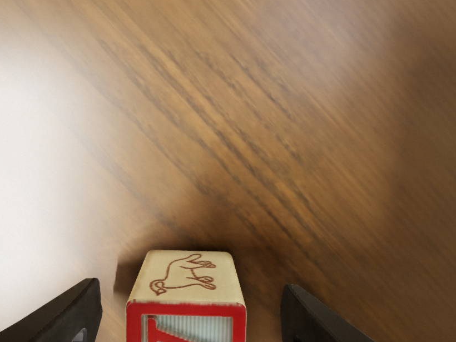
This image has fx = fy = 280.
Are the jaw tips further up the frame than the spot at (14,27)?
No.
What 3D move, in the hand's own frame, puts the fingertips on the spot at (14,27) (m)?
0.059 metres left / 0.083 metres up / 0.026 metres forward.
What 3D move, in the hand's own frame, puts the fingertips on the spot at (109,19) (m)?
0.027 metres left / 0.086 metres up / 0.026 metres forward.
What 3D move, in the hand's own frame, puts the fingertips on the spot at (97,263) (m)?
0.033 metres left / 0.005 metres up / 0.010 metres forward.
